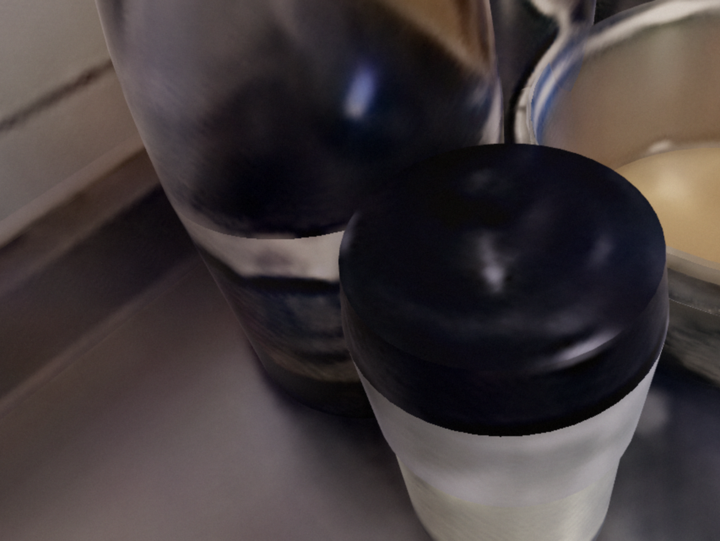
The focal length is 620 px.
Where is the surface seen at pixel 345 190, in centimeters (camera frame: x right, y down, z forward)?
(-0.3, -1.9, 14.4)

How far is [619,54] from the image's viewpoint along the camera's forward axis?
24.2cm

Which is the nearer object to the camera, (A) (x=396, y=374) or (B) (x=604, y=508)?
(A) (x=396, y=374)

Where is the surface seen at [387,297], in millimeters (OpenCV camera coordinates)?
(5, 5, 116)

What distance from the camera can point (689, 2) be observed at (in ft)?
0.772

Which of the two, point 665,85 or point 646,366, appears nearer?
point 646,366

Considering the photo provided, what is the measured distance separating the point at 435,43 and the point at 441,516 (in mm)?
113

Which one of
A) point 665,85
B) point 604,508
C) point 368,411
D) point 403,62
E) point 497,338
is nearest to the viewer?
point 497,338

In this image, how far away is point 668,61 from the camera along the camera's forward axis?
0.248 metres

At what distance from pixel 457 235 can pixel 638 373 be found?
0.042 meters

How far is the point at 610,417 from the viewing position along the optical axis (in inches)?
4.43

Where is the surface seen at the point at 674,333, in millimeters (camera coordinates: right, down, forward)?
(91, 18, 180)

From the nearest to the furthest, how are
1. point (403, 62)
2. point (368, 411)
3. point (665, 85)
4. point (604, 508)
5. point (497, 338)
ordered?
point (497, 338) < point (403, 62) < point (604, 508) < point (368, 411) < point (665, 85)

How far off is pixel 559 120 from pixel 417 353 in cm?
16.2

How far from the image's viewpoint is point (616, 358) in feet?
0.338

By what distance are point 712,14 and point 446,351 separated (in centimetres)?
20.9

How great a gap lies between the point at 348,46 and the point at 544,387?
7.6cm

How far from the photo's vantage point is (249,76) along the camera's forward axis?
126 millimetres

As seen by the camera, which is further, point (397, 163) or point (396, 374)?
point (397, 163)

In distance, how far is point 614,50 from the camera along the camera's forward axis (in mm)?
239

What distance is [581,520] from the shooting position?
0.501 feet

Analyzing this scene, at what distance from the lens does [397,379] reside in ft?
0.367

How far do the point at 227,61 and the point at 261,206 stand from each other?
0.116 feet
